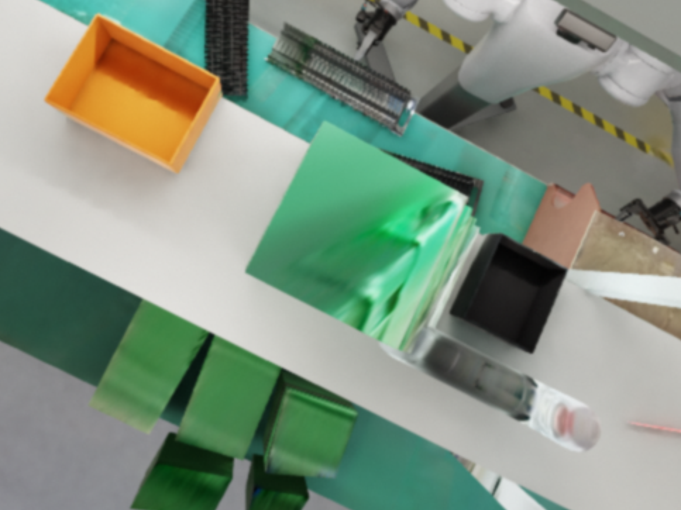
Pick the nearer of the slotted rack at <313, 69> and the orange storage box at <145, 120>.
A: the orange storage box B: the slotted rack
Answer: A
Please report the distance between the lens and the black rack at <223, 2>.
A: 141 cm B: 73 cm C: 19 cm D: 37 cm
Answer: A
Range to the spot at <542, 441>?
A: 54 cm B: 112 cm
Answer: B
